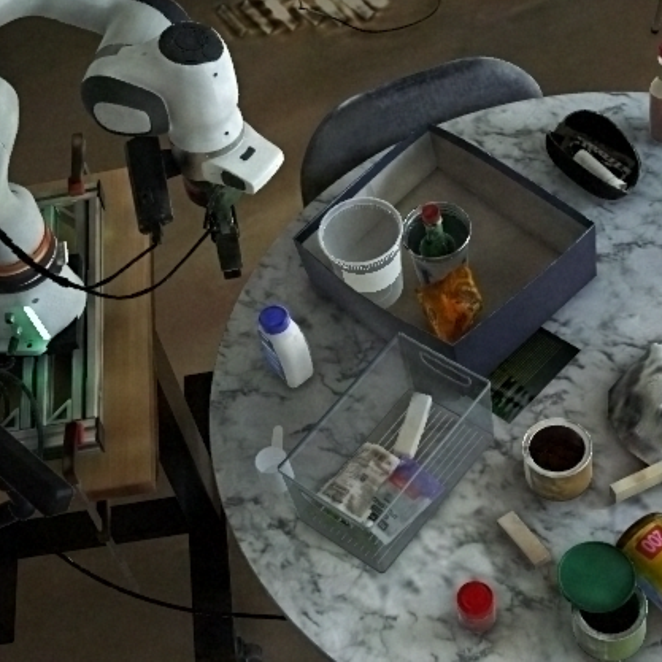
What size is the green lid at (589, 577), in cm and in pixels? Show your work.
True span ≈ 8.8 cm
Edges: (557, 577), (636, 577)
Span in pixels = 636 − 557 = 79 px
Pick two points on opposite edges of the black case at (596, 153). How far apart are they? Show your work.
True span ≈ 10.3 cm
Edges: (571, 179), (620, 130)
Span in pixels = √((620 − 571)² + (179 − 130)²) = 69 px
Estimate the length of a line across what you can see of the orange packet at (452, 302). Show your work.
True span ≈ 7.8 cm
Edges: (439, 278), (467, 329)
Span in pixels = √((467 − 439)² + (329 − 278)²) = 58 px
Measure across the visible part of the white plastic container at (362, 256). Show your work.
True span ≈ 11.0 cm
Edges: (325, 252), (401, 252)
Span in pixels = 401 − 325 = 76 px
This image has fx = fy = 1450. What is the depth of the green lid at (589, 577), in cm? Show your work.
Distance = focal length × true span / span in pixels = 1450 × 8.8 / 79 = 161.5 cm
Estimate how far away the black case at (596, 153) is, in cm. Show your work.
Distance = focal length × true span / span in pixels = 1450 × 10.3 / 69 = 216.4 cm
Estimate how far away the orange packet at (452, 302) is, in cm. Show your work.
Distance = focal length × true span / span in pixels = 1450 × 7.8 / 58 = 195.0 cm
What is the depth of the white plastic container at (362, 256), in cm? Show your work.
Distance = focal length × true span / span in pixels = 1450 × 11.0 / 76 = 209.9 cm
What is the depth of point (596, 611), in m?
1.658
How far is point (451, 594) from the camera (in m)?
1.783
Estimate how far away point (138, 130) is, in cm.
162.9
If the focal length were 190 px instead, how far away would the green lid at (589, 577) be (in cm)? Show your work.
Distance = focal length × true span / span in pixels = 190 × 8.8 / 79 = 21.2 cm
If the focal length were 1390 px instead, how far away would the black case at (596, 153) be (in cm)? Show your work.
Distance = focal length × true span / span in pixels = 1390 × 10.3 / 69 = 207.5 cm
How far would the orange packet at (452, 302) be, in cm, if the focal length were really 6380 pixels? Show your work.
Distance = focal length × true span / span in pixels = 6380 × 7.8 / 58 = 858.0 cm
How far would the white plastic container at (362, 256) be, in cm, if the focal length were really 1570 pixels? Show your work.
Distance = focal length × true span / span in pixels = 1570 × 11.0 / 76 = 227.2 cm
